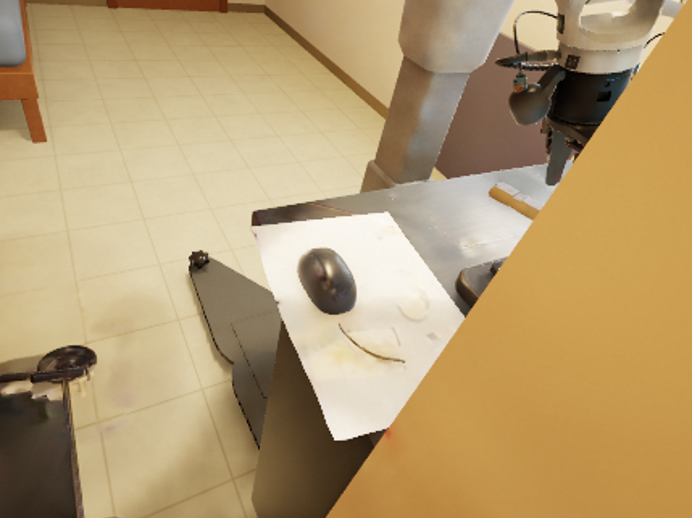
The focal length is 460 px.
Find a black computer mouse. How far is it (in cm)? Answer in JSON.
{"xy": [337, 291], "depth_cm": 50.1}
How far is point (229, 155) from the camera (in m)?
2.135
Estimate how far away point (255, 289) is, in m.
1.454
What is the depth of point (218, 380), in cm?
125.8
